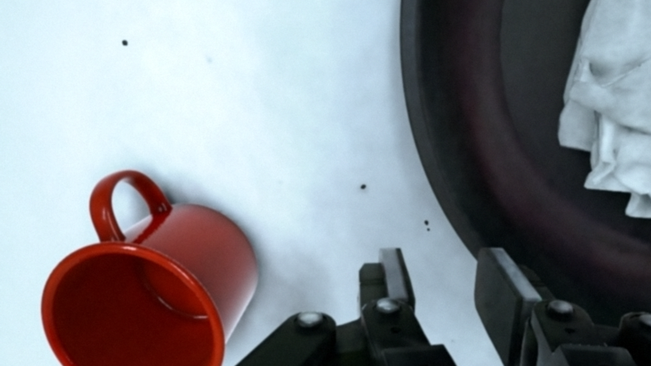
Input: wrist cam says up or down from the gripper's centerline for the spot at pixel <396, 36>?
1) up
2) down
Output: 1)
Input: Quick one: fingertip distance to the spot at pixel <370, 106>?
1) 0.14 m
2) 0.06 m
Output: 1)
Input: side-to-side offset of the red mug from fingertips
1) 0.16 m to the left
2) 0.16 m to the right
Output: 1)
Input: Say whether the arm needs to shift left or right to align with the spot at pixel <163, 138>.
1) left
2) right
Output: 1)
Input: Advance the TCP 0.09 m along its approach direction: would it remain short of the red mug?
1) Yes
2) No
Output: 1)
